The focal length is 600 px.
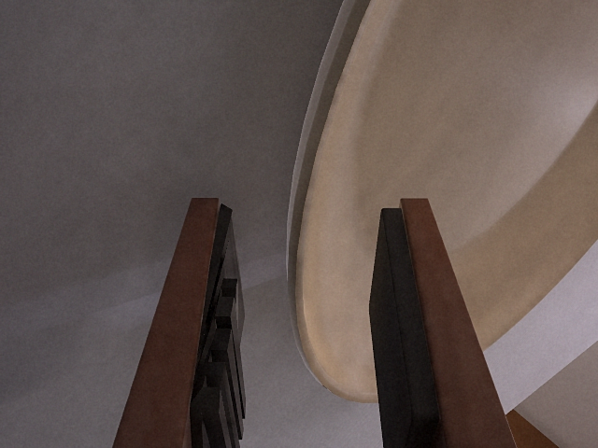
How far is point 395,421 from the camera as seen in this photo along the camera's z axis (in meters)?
0.079

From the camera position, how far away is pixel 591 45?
0.180m

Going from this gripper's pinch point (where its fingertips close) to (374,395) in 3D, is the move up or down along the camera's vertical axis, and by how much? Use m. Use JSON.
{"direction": "down", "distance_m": 0.040}

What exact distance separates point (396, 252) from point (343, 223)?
54 millimetres

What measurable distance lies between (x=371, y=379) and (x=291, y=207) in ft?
0.270

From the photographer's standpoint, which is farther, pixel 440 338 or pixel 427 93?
pixel 427 93

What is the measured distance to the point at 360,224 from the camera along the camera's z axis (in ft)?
0.485

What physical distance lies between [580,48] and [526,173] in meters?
0.043

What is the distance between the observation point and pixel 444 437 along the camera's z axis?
0.213 feet

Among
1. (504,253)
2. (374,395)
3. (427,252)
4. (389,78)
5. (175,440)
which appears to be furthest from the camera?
(504,253)

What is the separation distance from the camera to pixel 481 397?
68 mm

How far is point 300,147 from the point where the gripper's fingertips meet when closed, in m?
0.020

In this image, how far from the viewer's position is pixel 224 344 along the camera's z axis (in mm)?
75

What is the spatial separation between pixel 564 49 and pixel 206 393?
149mm

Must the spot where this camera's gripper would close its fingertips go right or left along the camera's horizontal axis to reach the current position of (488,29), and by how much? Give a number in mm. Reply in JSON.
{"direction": "right", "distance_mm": 42}

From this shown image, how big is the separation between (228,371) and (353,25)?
1.88 inches

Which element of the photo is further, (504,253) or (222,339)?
(504,253)

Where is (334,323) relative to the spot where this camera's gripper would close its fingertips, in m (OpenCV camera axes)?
(0.007, 0.018, 0.045)

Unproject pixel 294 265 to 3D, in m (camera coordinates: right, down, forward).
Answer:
(-0.001, 0.007, 0.100)

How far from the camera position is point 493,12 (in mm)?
135

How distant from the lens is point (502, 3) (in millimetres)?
135

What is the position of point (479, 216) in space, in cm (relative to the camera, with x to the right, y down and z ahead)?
(5.9, -0.3, 19.5)

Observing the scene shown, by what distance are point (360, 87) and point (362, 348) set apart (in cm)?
7.6

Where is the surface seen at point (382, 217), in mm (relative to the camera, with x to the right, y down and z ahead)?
(13, -1, 91)

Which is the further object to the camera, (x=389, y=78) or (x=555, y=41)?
(x=555, y=41)

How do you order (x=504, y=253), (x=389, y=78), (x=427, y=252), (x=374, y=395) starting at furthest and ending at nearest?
(x=504, y=253) → (x=374, y=395) → (x=389, y=78) → (x=427, y=252)

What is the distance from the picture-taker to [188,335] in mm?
74
